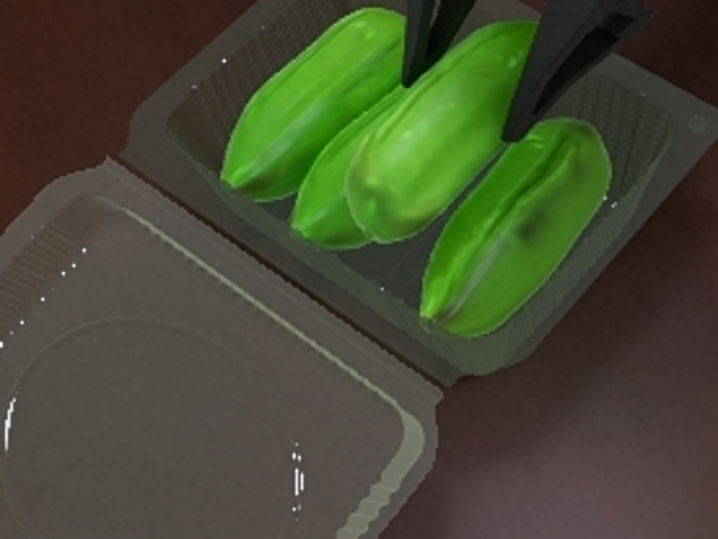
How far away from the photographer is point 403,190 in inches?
22.79

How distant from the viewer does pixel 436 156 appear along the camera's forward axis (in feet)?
1.91

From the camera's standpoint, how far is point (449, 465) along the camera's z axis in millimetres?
607

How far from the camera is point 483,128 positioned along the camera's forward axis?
58.8cm

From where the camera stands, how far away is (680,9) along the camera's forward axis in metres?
0.72

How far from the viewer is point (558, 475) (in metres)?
0.60

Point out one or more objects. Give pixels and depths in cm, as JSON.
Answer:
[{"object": "green vegetable", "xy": [418, 130], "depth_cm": 58.2}, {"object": "clear plastic box", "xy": [120, 439], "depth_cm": 61.9}]

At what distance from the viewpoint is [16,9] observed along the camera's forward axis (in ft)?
2.60
